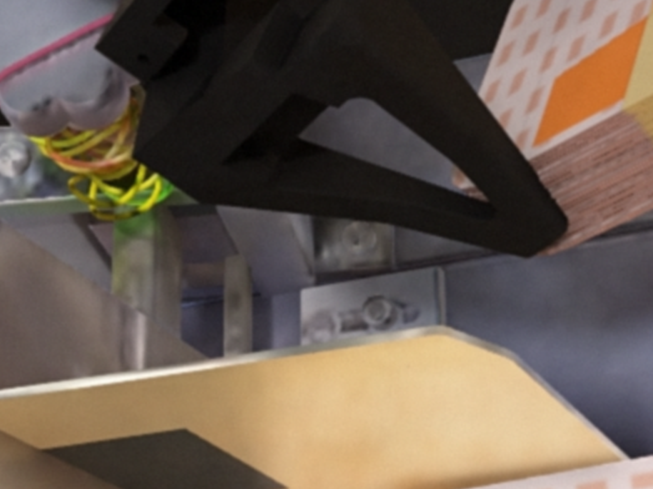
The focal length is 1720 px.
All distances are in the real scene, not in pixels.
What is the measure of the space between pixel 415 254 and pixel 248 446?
0.490ft

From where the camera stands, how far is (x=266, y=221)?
0.501 meters

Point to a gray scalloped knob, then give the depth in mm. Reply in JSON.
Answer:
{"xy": [32, 87], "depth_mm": 418}

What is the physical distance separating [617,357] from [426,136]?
6.92 inches

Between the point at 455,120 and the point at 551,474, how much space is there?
0.122 metres

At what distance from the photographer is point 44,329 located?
1.367 ft

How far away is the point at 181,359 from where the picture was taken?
0.481 m

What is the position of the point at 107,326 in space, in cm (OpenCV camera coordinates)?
(-5.6, 2.1, 44.6)

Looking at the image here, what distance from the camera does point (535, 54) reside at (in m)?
0.394

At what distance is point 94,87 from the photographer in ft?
1.363

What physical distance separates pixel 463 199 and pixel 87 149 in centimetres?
13.4

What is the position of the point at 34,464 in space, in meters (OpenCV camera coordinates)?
(-0.068, 0.051, 0.402)

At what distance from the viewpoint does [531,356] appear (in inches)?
20.12

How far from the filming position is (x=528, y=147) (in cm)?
36.4

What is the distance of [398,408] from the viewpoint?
0.380 m
